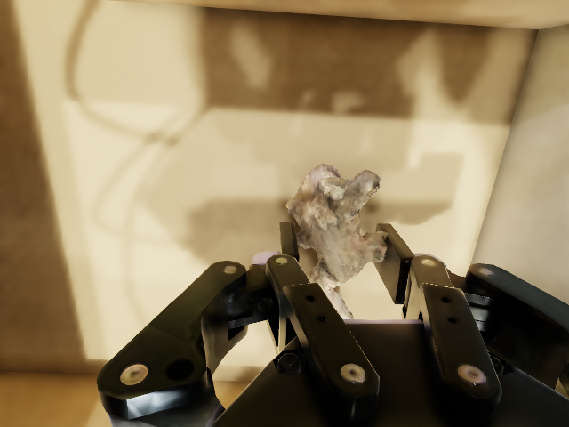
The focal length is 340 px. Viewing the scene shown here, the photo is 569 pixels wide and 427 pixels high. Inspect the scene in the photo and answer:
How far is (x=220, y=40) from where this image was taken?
6.16 inches

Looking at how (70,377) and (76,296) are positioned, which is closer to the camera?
(76,296)

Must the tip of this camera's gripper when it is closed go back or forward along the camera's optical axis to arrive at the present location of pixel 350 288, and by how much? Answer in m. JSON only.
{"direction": "forward", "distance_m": 0.034}

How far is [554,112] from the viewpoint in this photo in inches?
5.68

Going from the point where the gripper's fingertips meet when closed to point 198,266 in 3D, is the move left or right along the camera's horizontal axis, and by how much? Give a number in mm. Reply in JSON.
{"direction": "left", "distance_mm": 75}

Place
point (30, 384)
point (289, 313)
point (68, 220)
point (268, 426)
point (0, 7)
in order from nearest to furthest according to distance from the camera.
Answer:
point (268, 426), point (289, 313), point (0, 7), point (68, 220), point (30, 384)

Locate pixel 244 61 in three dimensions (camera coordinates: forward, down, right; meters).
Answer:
(0.160, -0.071, -0.019)

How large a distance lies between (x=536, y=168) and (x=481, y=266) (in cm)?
6.4

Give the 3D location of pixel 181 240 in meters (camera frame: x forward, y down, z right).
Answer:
(0.194, 0.016, -0.059)

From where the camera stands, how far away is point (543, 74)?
0.151m

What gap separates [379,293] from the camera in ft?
0.680

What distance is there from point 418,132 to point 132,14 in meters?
0.146

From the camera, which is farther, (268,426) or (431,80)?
(431,80)

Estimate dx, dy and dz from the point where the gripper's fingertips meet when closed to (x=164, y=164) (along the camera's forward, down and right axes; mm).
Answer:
(5, -39, -88)

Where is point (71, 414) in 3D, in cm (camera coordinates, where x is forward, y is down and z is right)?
(20.4, 12.1, -12.8)

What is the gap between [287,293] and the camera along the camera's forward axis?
0.098 meters

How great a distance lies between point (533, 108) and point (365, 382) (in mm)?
155

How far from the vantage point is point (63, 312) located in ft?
0.696

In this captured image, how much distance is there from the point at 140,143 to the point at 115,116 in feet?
0.056

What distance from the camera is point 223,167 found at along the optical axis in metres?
0.178

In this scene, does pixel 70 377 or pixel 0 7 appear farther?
pixel 70 377

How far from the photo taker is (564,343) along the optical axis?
92 mm

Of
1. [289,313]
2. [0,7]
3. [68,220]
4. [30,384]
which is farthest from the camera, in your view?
[30,384]

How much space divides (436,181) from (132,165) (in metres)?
0.162

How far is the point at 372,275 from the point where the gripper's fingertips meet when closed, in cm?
4.8

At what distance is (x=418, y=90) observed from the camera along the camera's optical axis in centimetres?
16.5

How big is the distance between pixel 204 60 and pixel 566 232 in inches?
6.77
